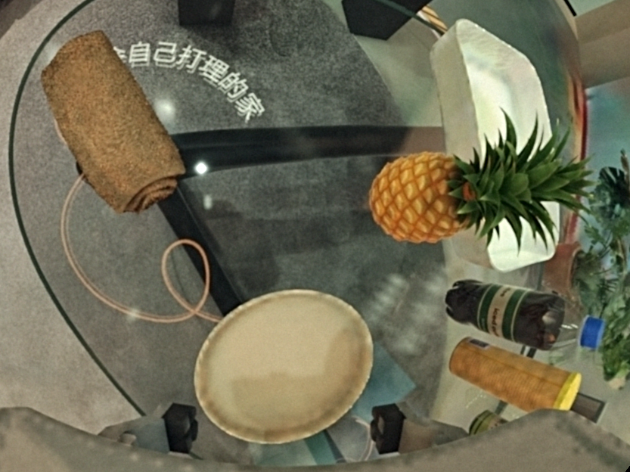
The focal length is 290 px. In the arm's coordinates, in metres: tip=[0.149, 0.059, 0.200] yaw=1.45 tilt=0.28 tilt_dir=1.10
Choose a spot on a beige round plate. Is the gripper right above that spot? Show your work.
Beige round plate: at (271, 349)
Spot straight below the gripper: (238, 312)
Offset right in the image ≈ 0.035 m
Offset up in the image ≈ -0.045 m
Image right, in the arm's axes = (cos(yaw), sin(yaw)) = (cos(1.45), sin(1.45)) = (0.121, 0.993)
Image up, in the arm's axes = (-sin(yaw), cos(yaw)) = (-0.993, 0.121)
Move = offset right × image right + offset up × image up = 0.035 × (0.121, 0.993) + (-0.045) × (-0.993, 0.121) = (0.049, 0.029) m
Goal = tip + move = (0.149, 0.059) + (0.049, 0.029) = (0.198, 0.088) m
Distance to move = √(0.049² + 0.029²) = 0.057 m
Lined up (within 0.02 m)? 0.057 ≥ 0.02, so no
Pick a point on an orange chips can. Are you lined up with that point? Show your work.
Orange chips can: at (508, 366)
Spot straight below the gripper: (238, 312)
Offset right in the image ≈ 0.322 m
Offset up in the image ≈ -0.100 m
Image right, in the arm's axes = (cos(yaw), sin(yaw)) = (cos(1.45), sin(1.45)) = (0.121, 0.993)
Image up, in the arm's axes = (-sin(yaw), cos(yaw)) = (-0.993, 0.121)
Move = offset right × image right + offset up × image up = 0.322 × (0.121, 0.993) + (-0.100) × (-0.993, 0.121) = (0.138, 0.308) m
Goal = tip + move = (0.149, 0.059) + (0.138, 0.308) = (0.287, 0.367) m
Distance to move = √(0.138² + 0.308²) = 0.338 m
Lined up (within 0.02 m)? 0.338 ≥ 0.02, so no
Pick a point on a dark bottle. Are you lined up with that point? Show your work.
Dark bottle: at (468, 299)
Spot straight below the gripper: (238, 312)
Offset right in the image ≈ 0.275 m
Offset up in the image ≈ -0.010 m, after correcting for the viewing angle (in raw pixels, the point is above the landing spot)
Image right, in the arm's axes = (cos(yaw), sin(yaw)) = (cos(1.45), sin(1.45)) = (0.121, 0.993)
Image up, in the arm's axes = (-sin(yaw), cos(yaw)) = (-0.993, 0.121)
Move = offset right × image right + offset up × image up = 0.275 × (0.121, 0.993) + (-0.010) × (-0.993, 0.121) = (0.043, 0.272) m
Goal = tip + move = (0.149, 0.059) + (0.043, 0.272) = (0.192, 0.331) m
Distance to move = √(0.043² + 0.272²) = 0.275 m
Lined up (within 0.02 m)? 0.275 ≥ 0.02, so no
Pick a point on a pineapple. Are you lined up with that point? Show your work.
Pineapple: at (520, 187)
Spot straight below the gripper: (238, 312)
Offset right in the image ≈ 0.157 m
Offset up in the image ≈ 0.111 m
Image right, in the arm's axes = (cos(yaw), sin(yaw)) = (cos(1.45), sin(1.45)) = (0.121, 0.993)
Image up, in the arm's axes = (-sin(yaw), cos(yaw)) = (-0.993, 0.121)
Move = offset right × image right + offset up × image up = 0.157 × (0.121, 0.993) + 0.111 × (-0.993, 0.121) = (-0.091, 0.169) m
Goal = tip + move = (0.149, 0.059) + (-0.091, 0.169) = (0.058, 0.228) m
Distance to move = √((-0.091)² + 0.169²) = 0.192 m
Lined up (within 0.02 m)? 0.192 ≥ 0.02, so no
